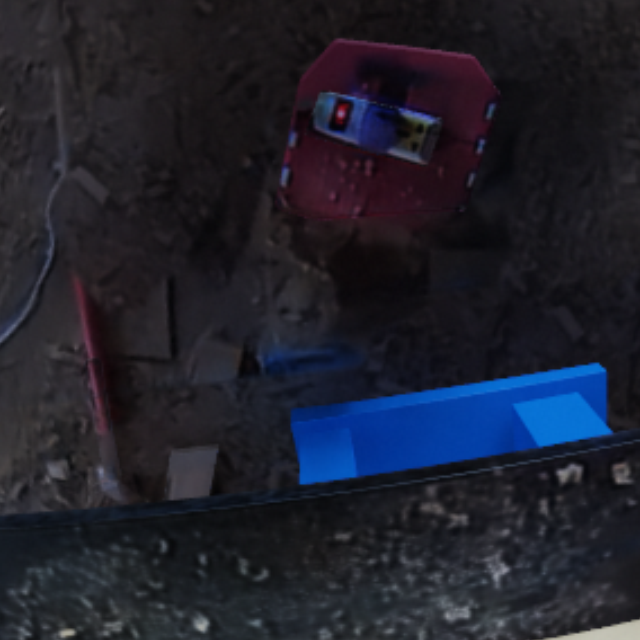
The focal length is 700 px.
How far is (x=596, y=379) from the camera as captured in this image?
0.951 m

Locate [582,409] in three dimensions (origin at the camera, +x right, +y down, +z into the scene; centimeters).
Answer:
(35.3, 12.3, 89.4)

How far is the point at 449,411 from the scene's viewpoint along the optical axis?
37.92 inches

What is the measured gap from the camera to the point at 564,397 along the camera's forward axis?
0.936m

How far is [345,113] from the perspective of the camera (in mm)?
679

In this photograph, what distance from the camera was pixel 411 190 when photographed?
726mm

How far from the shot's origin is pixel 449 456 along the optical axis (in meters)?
0.986

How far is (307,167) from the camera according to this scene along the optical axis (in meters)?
0.719

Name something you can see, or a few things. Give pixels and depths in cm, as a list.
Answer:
- broom (107, 492): 105.0 cm
- small rectangular box (386, 127): 68.3 cm

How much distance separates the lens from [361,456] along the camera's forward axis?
98.3 centimetres
